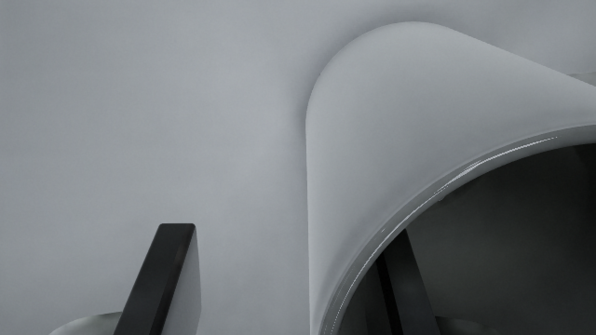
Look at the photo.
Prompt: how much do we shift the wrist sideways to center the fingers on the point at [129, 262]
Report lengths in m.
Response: 0.062 left

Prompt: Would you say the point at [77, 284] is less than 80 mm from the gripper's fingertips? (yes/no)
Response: No

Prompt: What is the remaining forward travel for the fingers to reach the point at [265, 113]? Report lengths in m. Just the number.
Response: 0.101

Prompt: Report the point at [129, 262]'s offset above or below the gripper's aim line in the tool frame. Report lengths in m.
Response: 0.064 down

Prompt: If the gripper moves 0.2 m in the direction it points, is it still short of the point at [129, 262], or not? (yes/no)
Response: No

